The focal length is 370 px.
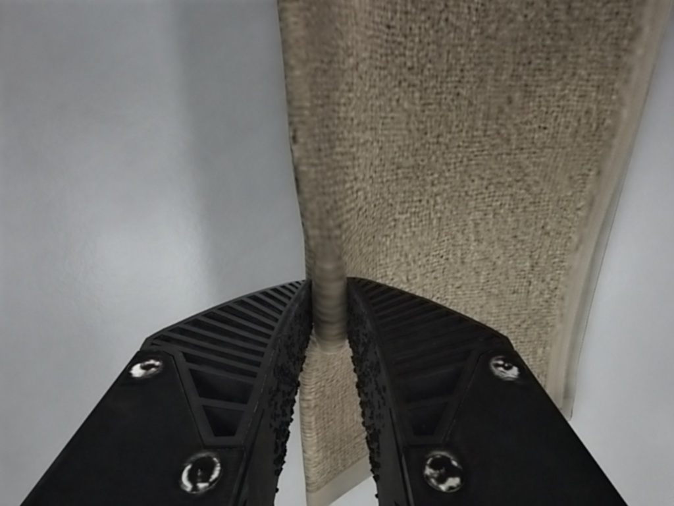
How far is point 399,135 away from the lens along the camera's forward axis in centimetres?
13.8

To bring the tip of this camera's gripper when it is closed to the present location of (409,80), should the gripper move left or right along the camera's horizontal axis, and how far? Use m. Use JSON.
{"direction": "right", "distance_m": 0.029}

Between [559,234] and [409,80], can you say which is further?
[559,234]

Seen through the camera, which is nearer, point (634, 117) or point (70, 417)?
point (634, 117)

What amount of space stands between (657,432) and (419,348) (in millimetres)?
296

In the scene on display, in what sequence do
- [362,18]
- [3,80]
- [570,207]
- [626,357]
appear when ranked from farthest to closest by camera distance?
[626,357]
[570,207]
[3,80]
[362,18]

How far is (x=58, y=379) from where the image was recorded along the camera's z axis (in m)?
0.188

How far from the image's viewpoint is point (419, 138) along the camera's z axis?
14.3 cm

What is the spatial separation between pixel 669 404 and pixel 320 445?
0.804 ft

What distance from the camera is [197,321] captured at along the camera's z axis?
8.3cm

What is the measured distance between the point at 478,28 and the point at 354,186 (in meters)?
0.082

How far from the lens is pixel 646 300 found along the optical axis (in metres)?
0.210

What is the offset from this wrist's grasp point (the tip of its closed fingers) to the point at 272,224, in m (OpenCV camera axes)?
(-0.028, -0.027, 0.054)

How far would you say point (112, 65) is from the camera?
0.140 m

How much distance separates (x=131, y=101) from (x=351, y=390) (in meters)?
0.152

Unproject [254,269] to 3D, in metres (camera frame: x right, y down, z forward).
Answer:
(-0.040, 0.008, 0.177)

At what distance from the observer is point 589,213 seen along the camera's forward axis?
175mm

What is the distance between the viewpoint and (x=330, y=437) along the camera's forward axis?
0.164m

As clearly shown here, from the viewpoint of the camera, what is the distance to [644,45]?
145mm

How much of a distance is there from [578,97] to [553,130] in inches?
0.60

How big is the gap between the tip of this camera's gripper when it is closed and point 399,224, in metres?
0.054

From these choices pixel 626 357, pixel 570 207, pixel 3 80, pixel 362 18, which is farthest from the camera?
pixel 626 357

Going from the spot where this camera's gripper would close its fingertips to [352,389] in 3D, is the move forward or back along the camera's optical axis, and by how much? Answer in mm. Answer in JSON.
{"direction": "forward", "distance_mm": 50}

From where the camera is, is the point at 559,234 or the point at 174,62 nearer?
the point at 174,62

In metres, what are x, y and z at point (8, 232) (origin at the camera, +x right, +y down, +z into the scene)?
(-0.142, -0.009, 0.158)

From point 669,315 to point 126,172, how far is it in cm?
30.0

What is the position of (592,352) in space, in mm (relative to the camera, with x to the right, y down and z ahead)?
(153, 60, 220)
